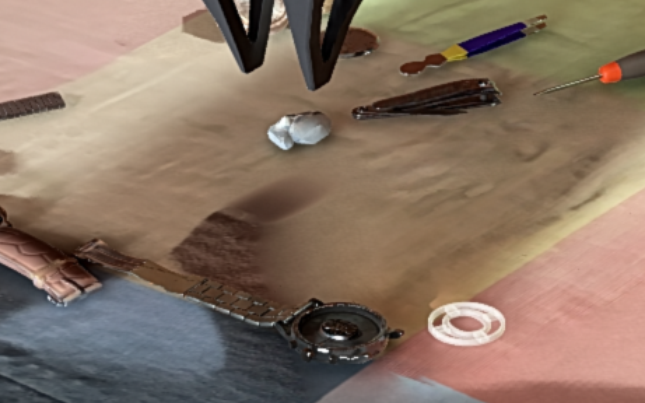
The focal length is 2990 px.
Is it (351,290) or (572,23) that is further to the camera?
(572,23)

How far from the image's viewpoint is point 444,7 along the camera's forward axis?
1.713 m

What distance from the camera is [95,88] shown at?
162.6 centimetres

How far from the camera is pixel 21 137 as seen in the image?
157.5 cm

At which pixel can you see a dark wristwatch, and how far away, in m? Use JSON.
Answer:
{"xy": [332, 340], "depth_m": 1.372}

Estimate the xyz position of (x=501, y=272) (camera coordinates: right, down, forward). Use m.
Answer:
(0.086, 0.034, 1.440)

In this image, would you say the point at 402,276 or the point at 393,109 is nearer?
the point at 402,276

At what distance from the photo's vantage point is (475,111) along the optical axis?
5.232 feet

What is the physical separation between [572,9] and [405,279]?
32.7 centimetres

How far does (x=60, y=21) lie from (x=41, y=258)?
0.965ft

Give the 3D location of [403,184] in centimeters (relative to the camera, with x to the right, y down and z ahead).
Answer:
(4.1, -0.9, 152.2)

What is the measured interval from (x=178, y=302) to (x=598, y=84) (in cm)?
31.7

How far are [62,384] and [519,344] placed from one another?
0.691 feet

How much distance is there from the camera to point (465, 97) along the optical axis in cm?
159.2

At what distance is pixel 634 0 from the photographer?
1.718 meters

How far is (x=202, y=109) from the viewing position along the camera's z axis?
1.601 meters

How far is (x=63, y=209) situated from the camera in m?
1.504

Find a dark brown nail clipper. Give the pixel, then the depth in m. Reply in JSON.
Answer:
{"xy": [424, 101], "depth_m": 1.588}
